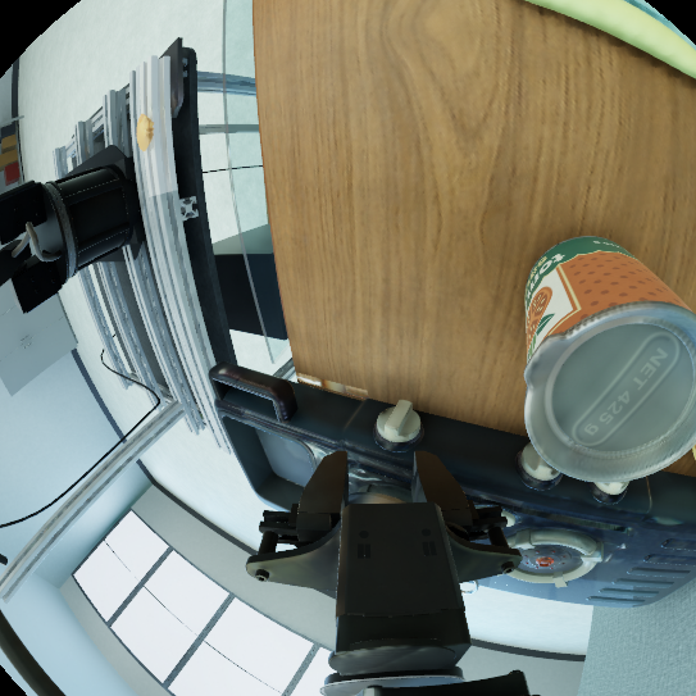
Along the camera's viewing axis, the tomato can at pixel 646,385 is 6.4 centimetres out.
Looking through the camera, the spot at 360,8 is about 9.8 centimetres away.
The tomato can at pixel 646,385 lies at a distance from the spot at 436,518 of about 7.4 centimetres.
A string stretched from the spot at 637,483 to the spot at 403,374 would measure 17.5 centimetres.
